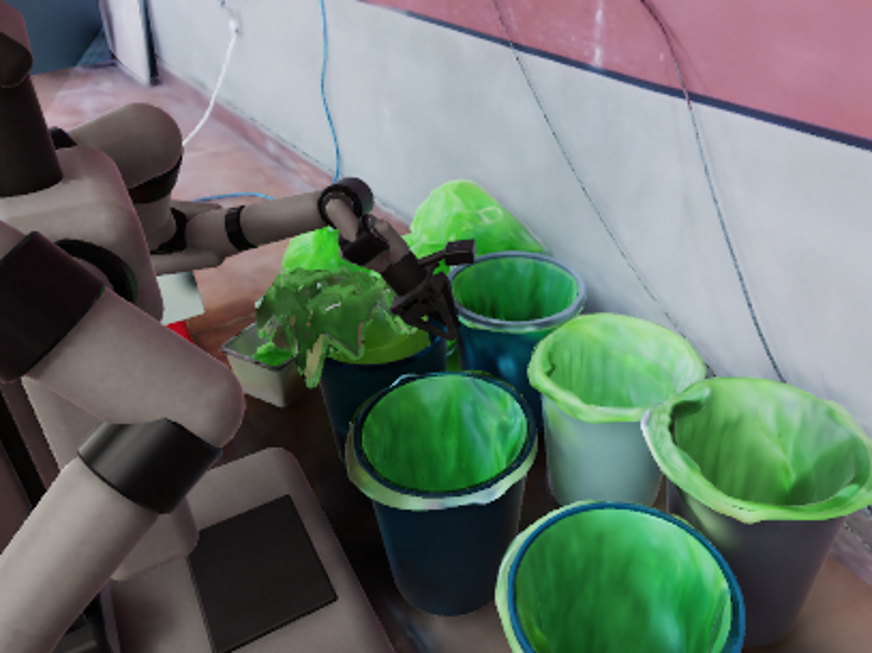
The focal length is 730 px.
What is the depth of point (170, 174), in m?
0.835
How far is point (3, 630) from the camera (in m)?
0.497
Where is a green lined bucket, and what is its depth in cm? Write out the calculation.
Pixel: (450, 437)
Endpoints: (441, 372), (441, 616)
Apparent span = 616 - 372 = 244 px
Actual span ≈ 35.6 cm
Distance = focal length · actual span / apparent span = 730 · 35.6 / 244 = 106.5 cm
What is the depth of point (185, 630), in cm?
87.4
